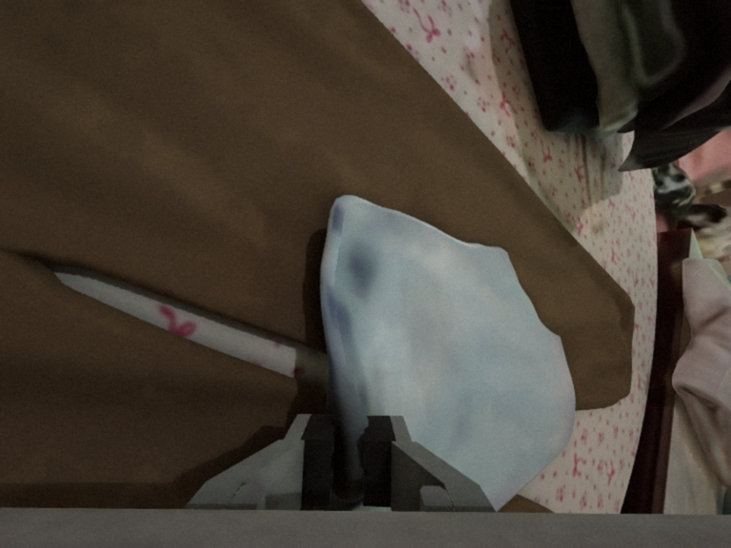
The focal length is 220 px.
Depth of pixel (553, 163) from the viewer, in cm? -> Approximately 27.1 centimeters.
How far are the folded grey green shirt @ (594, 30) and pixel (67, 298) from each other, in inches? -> The distance is about 17.3 inches.
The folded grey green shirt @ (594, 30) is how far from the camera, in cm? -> Looks like 21.5 centimeters.
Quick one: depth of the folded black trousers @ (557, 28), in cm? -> Close to 23.3 centimeters.
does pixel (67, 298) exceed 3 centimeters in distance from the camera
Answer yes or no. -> yes
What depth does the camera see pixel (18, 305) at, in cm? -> I'd estimate 7.4 centimeters.
